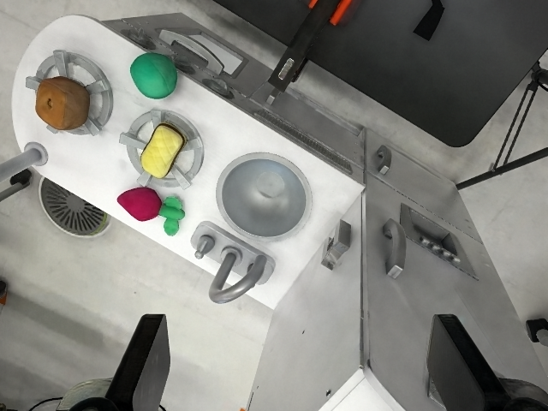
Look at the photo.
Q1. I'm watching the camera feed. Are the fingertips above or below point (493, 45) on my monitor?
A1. below

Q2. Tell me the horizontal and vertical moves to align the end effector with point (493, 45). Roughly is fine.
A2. 0.18 metres to the right / 0.08 metres up

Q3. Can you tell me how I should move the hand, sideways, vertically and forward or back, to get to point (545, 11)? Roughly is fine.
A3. 0.21 metres to the right / 0.11 metres up / 0.26 metres forward

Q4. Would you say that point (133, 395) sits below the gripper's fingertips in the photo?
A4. yes

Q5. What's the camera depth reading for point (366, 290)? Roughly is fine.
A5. 0.48 metres

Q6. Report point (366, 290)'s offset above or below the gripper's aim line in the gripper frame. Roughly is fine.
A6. 0.16 metres down

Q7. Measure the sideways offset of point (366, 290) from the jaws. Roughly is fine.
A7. 0.09 metres to the right

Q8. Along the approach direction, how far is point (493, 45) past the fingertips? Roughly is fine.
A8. 0.27 metres

